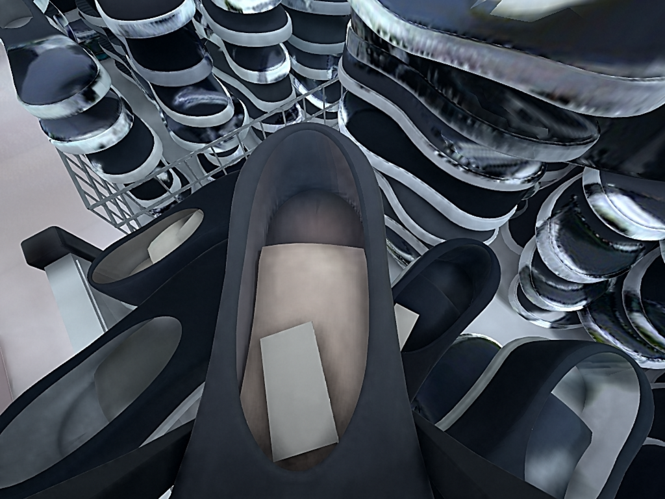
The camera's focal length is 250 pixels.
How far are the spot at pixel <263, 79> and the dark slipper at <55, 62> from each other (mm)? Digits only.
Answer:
227
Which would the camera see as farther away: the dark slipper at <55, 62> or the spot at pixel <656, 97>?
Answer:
dark slipper at <55, 62>
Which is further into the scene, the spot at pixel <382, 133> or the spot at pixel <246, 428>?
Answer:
spot at pixel <382, 133>
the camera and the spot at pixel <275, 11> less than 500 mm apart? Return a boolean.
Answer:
true
